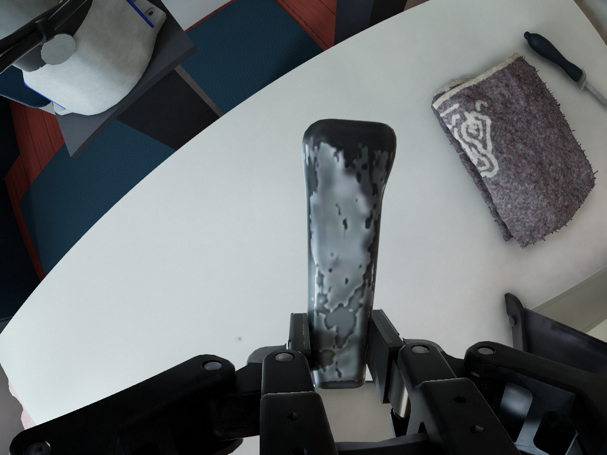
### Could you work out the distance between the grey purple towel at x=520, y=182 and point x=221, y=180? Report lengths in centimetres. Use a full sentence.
The distance of the grey purple towel at x=520, y=182 from point x=221, y=180 is about 29.4 centimeters.

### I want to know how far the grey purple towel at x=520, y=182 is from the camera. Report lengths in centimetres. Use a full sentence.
From where the picture was taken, the grey purple towel at x=520, y=182 is about 24.2 centimeters away.

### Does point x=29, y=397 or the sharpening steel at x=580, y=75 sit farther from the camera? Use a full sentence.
Checking point x=29, y=397 against the sharpening steel at x=580, y=75, the farther from the camera turns out to be point x=29, y=397.

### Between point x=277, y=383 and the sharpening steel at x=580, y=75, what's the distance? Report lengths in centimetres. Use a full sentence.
The distance separating point x=277, y=383 and the sharpening steel at x=580, y=75 is roughly 48.4 centimeters.

